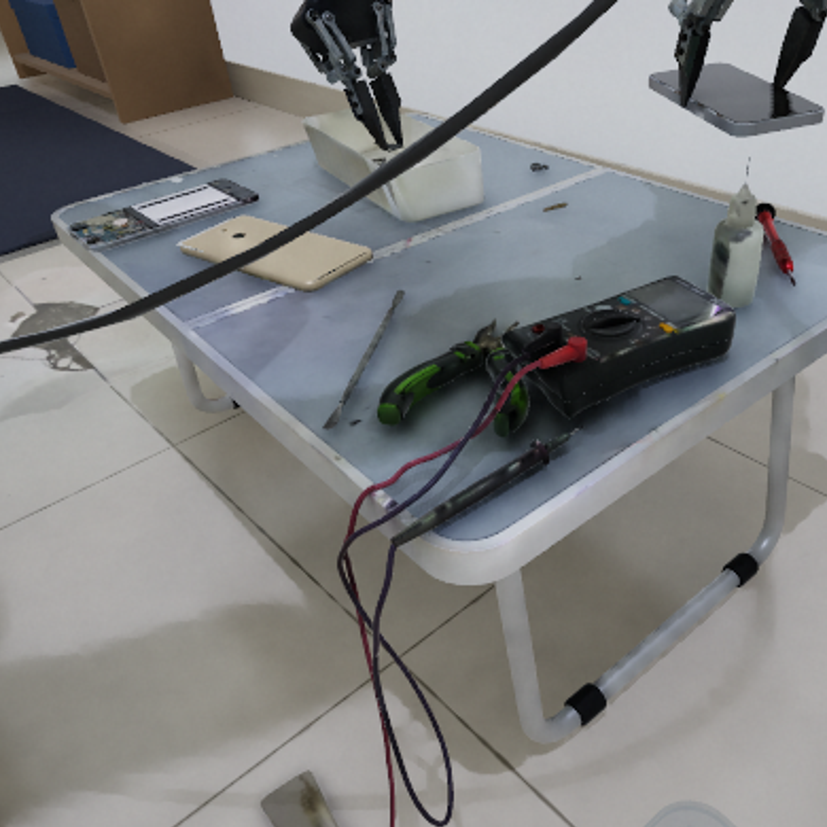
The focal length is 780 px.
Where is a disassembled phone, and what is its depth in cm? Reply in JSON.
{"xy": [204, 202], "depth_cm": 70.2}
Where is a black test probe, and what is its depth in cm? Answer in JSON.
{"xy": [484, 490], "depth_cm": 37.0}
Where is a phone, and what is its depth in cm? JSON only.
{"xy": [732, 96], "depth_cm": 55.7}
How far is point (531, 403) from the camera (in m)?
0.44
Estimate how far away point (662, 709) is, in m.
0.57
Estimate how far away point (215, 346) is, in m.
0.51
